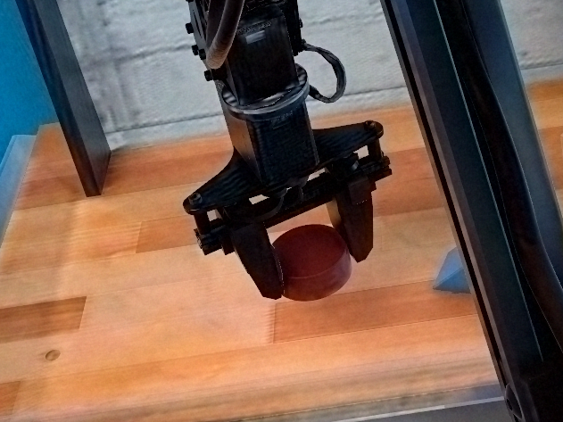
depth at pixel <55, 387> = 0.659 metres
the dark red cylinder located at <307, 251> depth from viewpoint = 0.621 metres
depth at pixel <256, 303> = 0.674 metres
viewer distance to pixel <466, 49> = 0.257 metres
